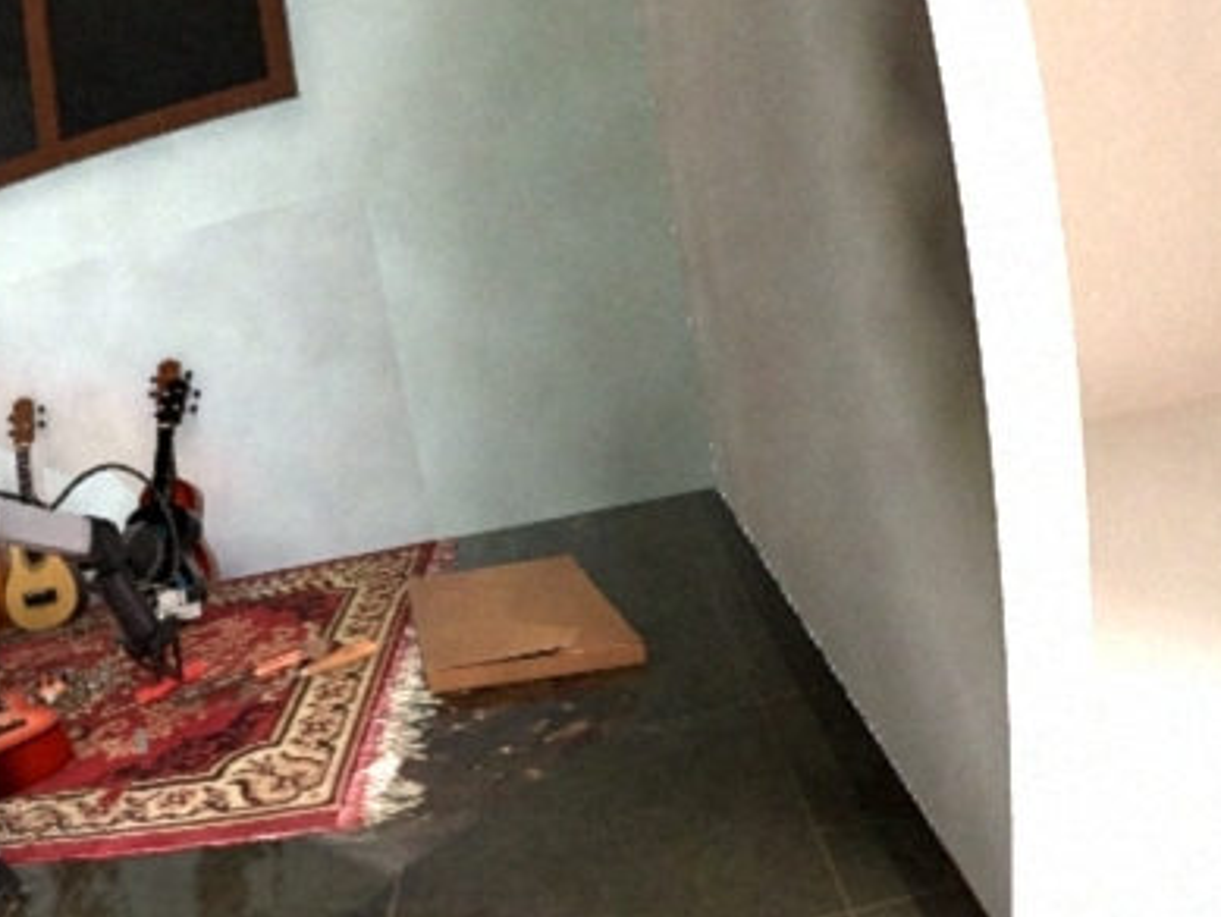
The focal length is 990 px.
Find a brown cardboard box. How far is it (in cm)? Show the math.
Position in the image: (550, 626)
Opposite edges: (414, 636), (612, 608)
Size in pixels = √((612 - 414)² + (636 - 608)²) = 200 px
Physical size ≈ 29.8 cm
Distance = focal length · physical size / size in pixels = 990 · 29.8 / 200 = 147.5 cm
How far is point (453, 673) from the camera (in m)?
1.278
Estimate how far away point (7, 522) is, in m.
1.027
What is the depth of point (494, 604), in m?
1.505
